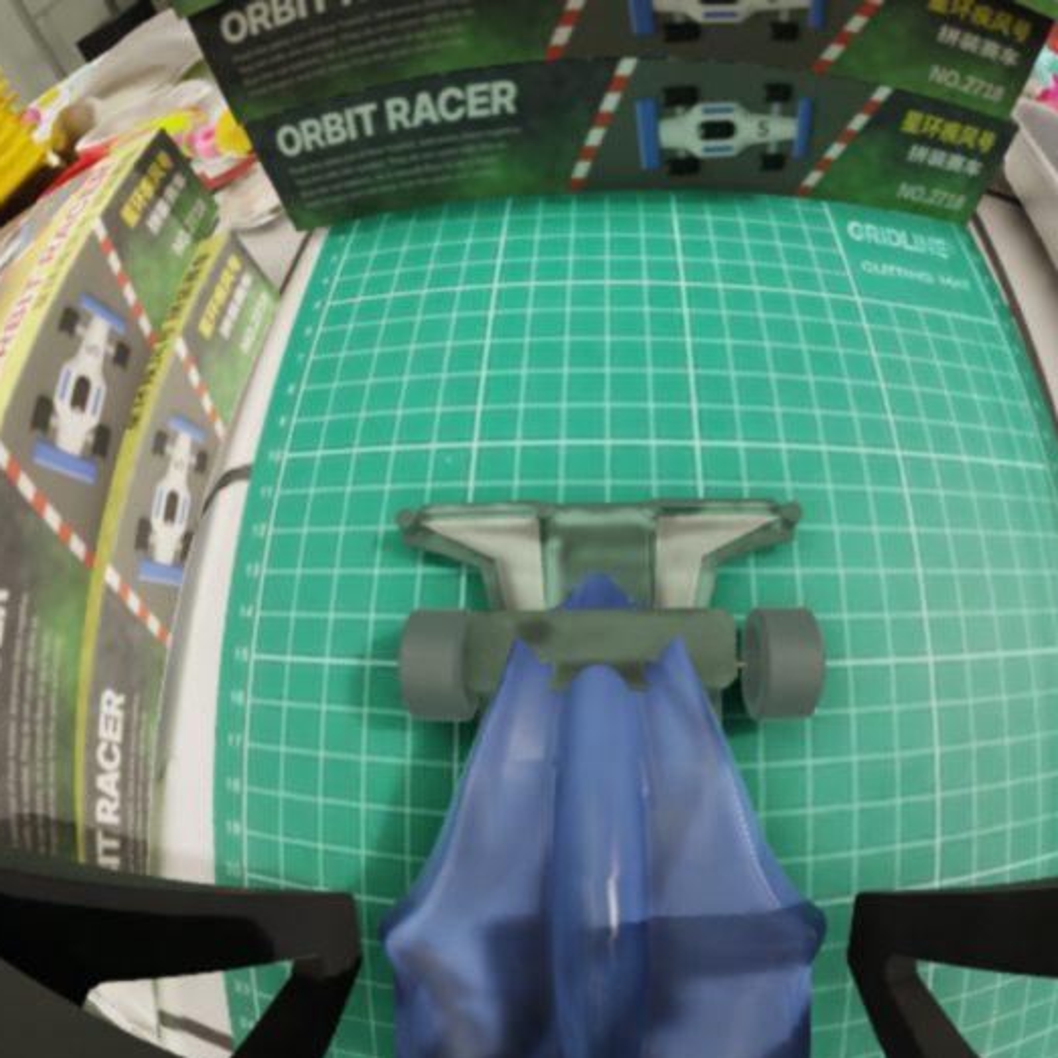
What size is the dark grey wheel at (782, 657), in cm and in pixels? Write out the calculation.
True size ≈ 2.0 cm
Opposite edges: (782, 606), (782, 719)
Size in pixels = 719 − 606 = 113 px
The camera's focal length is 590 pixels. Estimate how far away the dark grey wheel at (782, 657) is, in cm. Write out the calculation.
Distance = focal length × true size ÷ size in pixels = 590 × 2.0 ÷ 113 = 10.4 cm
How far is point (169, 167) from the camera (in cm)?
11.8
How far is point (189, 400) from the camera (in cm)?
14.2
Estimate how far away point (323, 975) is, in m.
0.068
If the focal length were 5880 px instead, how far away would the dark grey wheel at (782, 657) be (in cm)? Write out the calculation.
Distance = focal length × true size ÷ size in pixels = 5880 × 2.0 ÷ 113 = 104.1 cm
